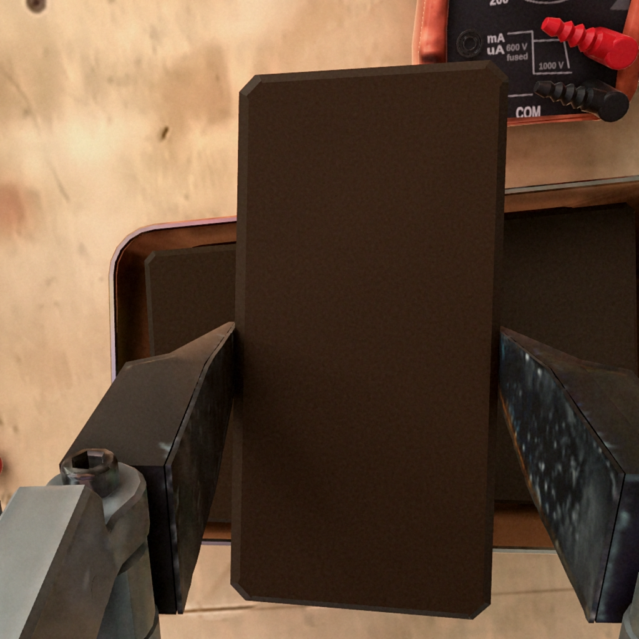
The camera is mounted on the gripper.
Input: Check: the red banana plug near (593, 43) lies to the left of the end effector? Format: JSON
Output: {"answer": false}
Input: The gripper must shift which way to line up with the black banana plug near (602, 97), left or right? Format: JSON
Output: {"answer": "right"}
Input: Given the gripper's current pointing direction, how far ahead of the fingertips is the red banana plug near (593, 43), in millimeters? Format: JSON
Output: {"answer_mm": 122}
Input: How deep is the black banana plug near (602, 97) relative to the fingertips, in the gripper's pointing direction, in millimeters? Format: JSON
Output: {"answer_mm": 127}
